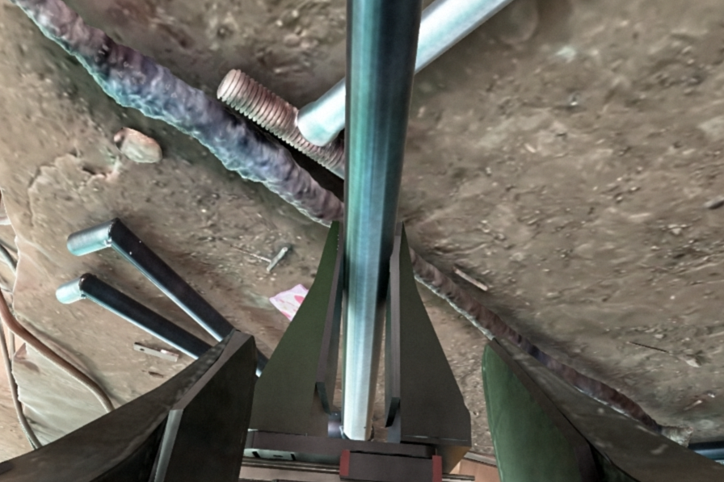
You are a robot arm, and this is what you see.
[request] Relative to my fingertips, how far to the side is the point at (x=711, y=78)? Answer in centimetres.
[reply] Right: 16.8 cm.
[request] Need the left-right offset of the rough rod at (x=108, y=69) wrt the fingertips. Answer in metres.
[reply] Left: 0.131 m.
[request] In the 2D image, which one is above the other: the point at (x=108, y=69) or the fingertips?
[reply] The point at (x=108, y=69).
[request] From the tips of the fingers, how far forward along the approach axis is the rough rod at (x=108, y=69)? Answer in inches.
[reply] 7.1 in.
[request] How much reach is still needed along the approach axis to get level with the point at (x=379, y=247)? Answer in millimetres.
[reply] 60 mm.
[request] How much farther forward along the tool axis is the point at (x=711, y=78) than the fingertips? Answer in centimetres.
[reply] 17.0 cm.
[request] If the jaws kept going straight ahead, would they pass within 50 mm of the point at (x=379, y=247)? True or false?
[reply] True.
